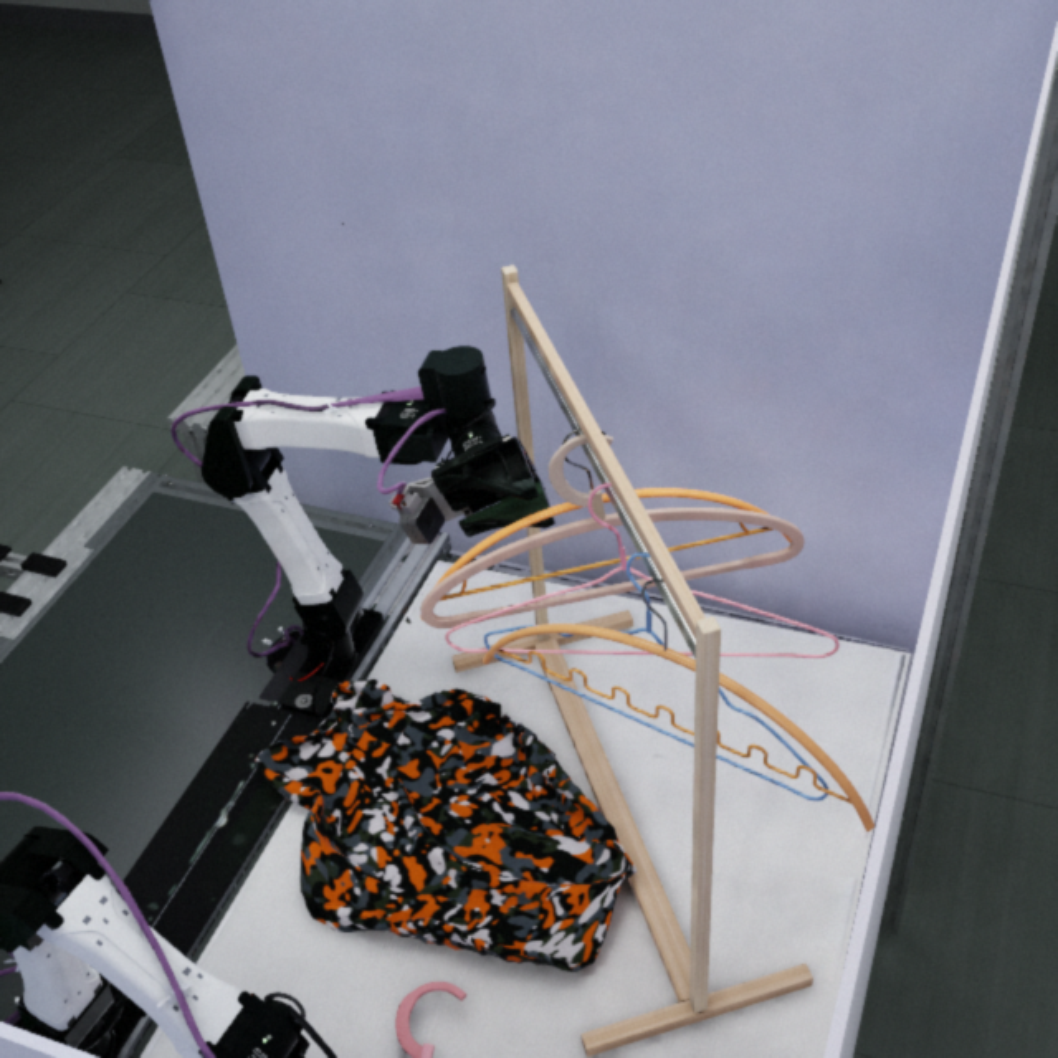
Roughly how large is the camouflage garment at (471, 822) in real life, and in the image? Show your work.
True size ≈ 45.2 cm
Edges: (274, 788), (624, 850)
Size in pixels = √((624 − 274)² + (850 − 788)²) = 355 px
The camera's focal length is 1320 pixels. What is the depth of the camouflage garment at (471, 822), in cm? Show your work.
Depth = focal length × true size ÷ size in pixels = 1320 × 45.2 ÷ 355 = 168.1 cm
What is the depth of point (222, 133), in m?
1.729
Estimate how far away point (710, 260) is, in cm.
158.4
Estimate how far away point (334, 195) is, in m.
1.728
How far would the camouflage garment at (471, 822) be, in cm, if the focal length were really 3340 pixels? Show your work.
Depth = focal length × true size ÷ size in pixels = 3340 × 45.2 ÷ 355 = 425.3 cm
